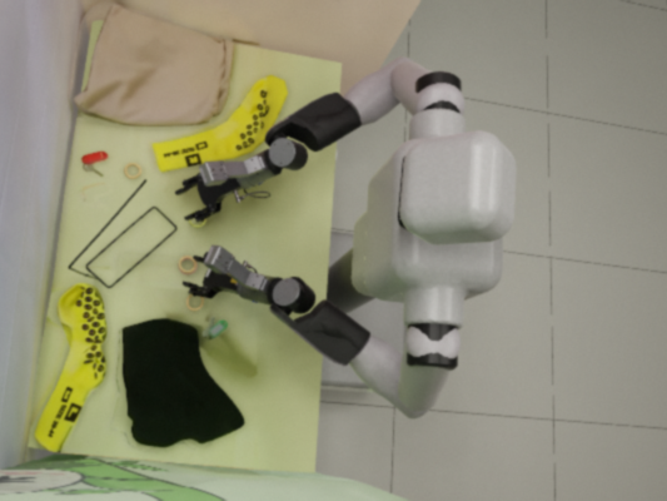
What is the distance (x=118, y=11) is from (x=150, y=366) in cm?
79.4

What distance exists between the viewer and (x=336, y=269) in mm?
1660

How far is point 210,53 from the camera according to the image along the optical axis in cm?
165.9

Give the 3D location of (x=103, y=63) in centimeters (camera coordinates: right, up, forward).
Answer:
(-51.6, 41.9, 154.3)

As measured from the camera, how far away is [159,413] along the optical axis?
56.52 inches

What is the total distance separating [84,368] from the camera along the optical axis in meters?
1.431

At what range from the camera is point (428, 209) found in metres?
0.969

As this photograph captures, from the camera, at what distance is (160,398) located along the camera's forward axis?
4.722 ft

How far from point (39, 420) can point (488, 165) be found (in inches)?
40.31

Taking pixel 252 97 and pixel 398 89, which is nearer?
pixel 398 89

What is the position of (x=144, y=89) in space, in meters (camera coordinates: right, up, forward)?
(-0.433, 0.369, 1.579)

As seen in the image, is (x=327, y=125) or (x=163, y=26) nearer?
(x=327, y=125)

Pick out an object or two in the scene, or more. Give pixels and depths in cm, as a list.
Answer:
- black cloth (153,355): 146.2 cm
- long yellow printed sock (248,124): 164.8 cm
- yellow dotted sock (81,332): 145.0 cm

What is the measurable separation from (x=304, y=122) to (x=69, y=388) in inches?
28.86

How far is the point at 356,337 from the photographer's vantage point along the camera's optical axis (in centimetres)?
136.3

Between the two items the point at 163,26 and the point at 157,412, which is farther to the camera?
the point at 163,26

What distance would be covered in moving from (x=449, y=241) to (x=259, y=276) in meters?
0.469

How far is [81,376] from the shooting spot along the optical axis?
1429mm
